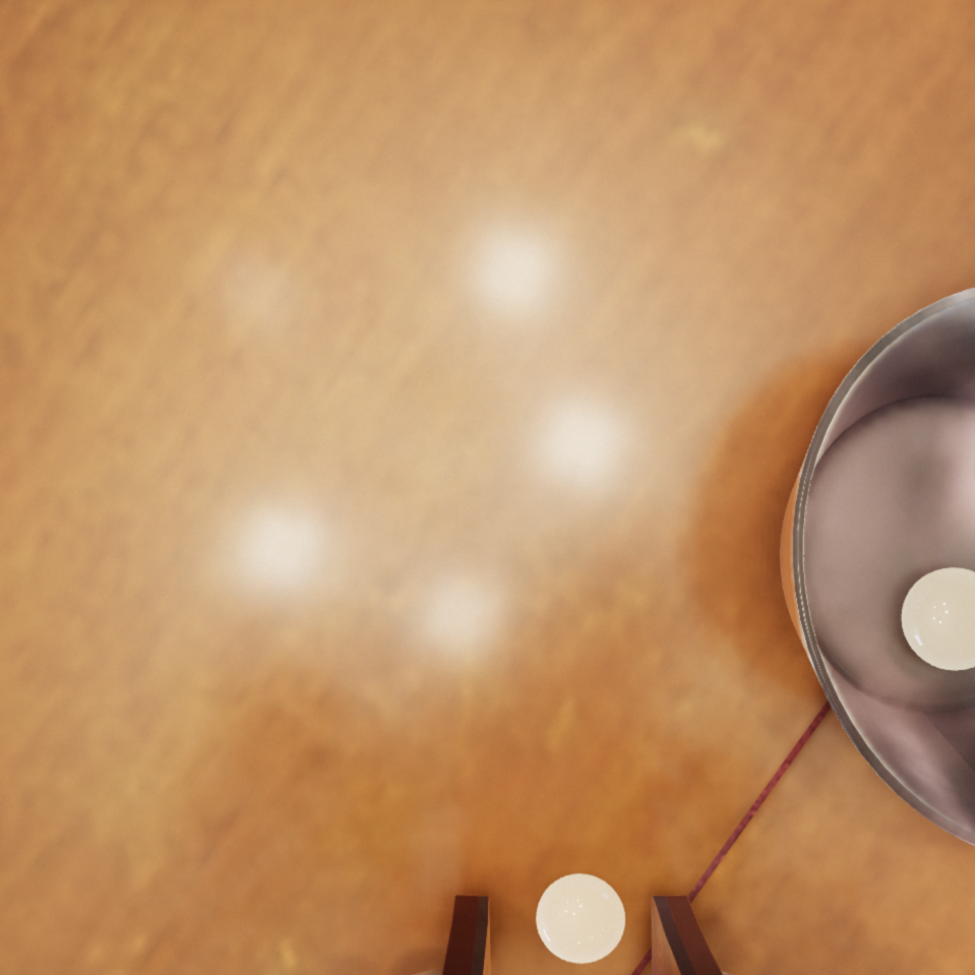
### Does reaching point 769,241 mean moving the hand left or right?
Confirmed: right.

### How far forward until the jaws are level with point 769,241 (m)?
0.006 meters in the pointing direction.

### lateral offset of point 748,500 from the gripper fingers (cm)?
Should be 3.6 centimeters right.

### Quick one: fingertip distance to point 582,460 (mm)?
Distance is 97 millimeters.

